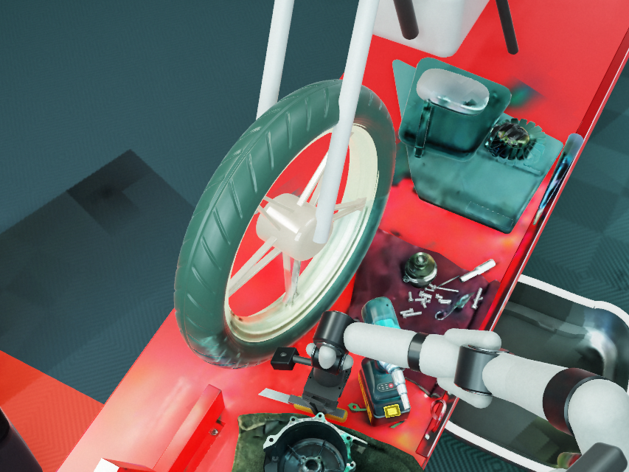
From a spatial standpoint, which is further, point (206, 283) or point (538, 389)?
point (206, 283)

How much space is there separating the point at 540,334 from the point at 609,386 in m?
1.50

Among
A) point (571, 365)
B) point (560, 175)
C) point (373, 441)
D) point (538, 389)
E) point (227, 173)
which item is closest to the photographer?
point (538, 389)

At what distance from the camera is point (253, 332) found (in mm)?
1793

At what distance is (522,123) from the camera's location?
2233mm

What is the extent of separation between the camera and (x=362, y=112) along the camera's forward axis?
1681 mm

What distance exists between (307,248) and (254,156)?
0.953ft

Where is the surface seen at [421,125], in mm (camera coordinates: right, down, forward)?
(246, -256, 2219)

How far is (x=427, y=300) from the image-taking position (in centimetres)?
200.3

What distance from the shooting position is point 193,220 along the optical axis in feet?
5.03

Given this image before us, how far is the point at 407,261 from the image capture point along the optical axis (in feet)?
6.61

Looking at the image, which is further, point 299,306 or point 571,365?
point 571,365

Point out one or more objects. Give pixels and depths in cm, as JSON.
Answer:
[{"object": "motorcycle wheel", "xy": [259, 158], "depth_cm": 151.6}, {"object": "round toothed component", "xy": [515, 138], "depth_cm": 219.7}, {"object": "flat scraper", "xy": [287, 400], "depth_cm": 187.8}]

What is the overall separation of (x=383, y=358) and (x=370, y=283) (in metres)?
0.45

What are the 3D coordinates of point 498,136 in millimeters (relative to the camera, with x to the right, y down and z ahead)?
(423, -228, 2211)

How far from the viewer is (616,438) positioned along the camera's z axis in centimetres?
120.7

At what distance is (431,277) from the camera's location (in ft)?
6.52

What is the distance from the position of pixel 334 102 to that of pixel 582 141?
85.0 cm
